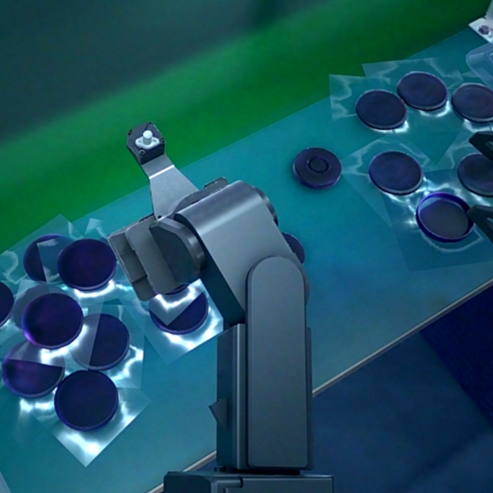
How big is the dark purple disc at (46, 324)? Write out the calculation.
True size ~ 9.0 cm
Endpoints: (9, 316), (95, 336)
Apparent size = sqrt((95 - 9)**2 + (336 - 316)**2) = 88 px
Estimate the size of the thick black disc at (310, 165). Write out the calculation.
True size ~ 5.4 cm
Endpoints: (294, 160), (339, 175)
Apparent size = sqrt((339 - 294)**2 + (175 - 160)**2) = 47 px
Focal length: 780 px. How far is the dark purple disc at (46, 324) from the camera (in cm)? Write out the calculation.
Distance from the camera = focal length * true size / apparent size = 780 * 9.0 / 88 = 79.8 cm
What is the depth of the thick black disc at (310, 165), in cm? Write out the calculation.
Distance from the camera = focal length * true size / apparent size = 780 * 5.4 / 47 = 89.6 cm
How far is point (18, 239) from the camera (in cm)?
86.5
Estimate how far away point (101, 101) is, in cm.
97.1
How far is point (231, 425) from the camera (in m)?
0.553
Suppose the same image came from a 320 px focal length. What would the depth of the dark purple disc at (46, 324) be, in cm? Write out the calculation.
Distance from the camera = focal length * true size / apparent size = 320 * 9.0 / 88 = 32.7 cm
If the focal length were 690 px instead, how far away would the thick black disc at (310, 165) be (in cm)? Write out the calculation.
Distance from the camera = focal length * true size / apparent size = 690 * 5.4 / 47 = 79.3 cm
